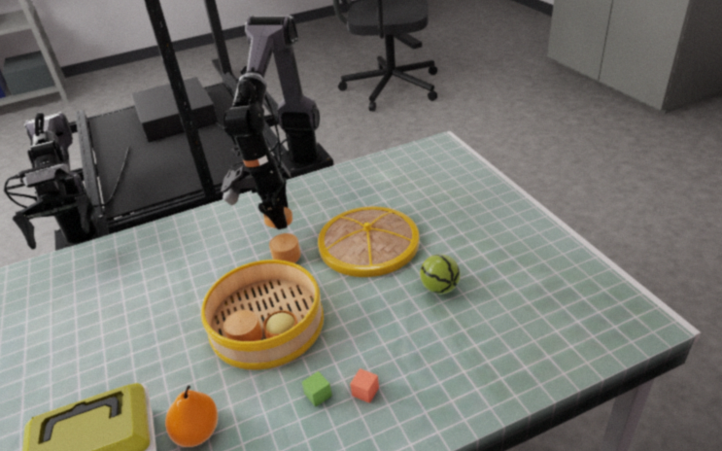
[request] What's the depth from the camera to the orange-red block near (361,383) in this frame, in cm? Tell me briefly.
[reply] Depth: 92.7 cm.
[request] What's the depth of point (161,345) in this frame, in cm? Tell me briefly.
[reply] Depth: 107.2 cm.
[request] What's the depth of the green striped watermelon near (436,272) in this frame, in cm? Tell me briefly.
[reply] Depth: 106.8 cm.
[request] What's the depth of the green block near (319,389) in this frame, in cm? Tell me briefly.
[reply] Depth: 92.5 cm.
